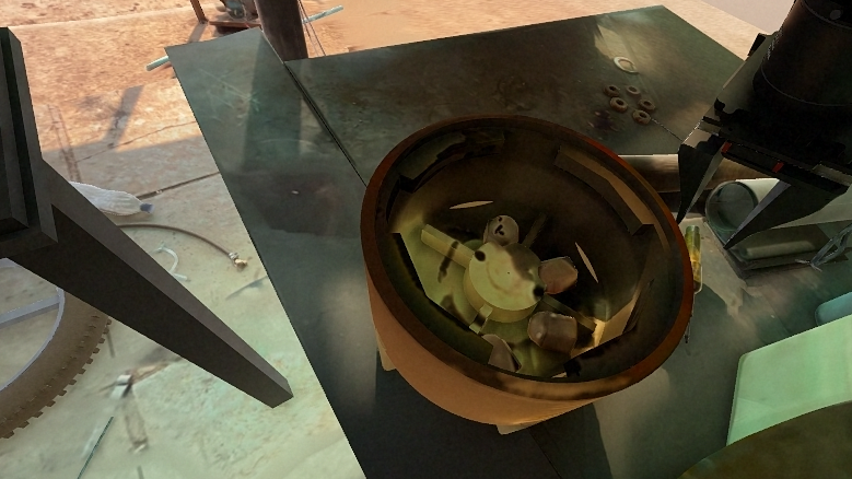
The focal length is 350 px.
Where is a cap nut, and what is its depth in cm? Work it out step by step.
Position in the image: (552, 338)
Opposite edges: (528, 325), (577, 337)
Size in pixels = √((577 - 528)² + (337 - 325)²) = 50 px
Physical size ≈ 2.2 cm
Distance from the camera = focal length · physical size / size in pixels = 350 · 2.2 / 50 = 15.4 cm
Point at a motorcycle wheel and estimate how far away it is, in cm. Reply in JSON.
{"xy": [51, 366], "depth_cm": 81.3}
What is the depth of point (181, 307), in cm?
43.8
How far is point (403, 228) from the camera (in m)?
0.175
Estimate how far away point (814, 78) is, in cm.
17.5
